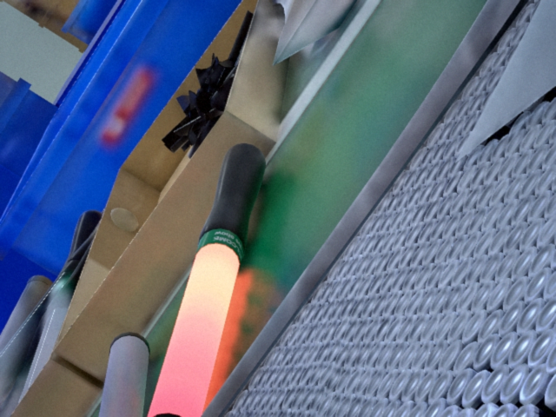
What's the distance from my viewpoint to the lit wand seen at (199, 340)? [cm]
83 cm.
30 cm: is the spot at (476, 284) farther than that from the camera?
Yep.
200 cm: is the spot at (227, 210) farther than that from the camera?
Nope.
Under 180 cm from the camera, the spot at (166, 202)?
Yep.
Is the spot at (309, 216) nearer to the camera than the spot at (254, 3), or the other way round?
The spot at (309, 216).
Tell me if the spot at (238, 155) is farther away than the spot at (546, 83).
Yep.
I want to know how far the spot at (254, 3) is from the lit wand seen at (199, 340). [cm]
70 cm.
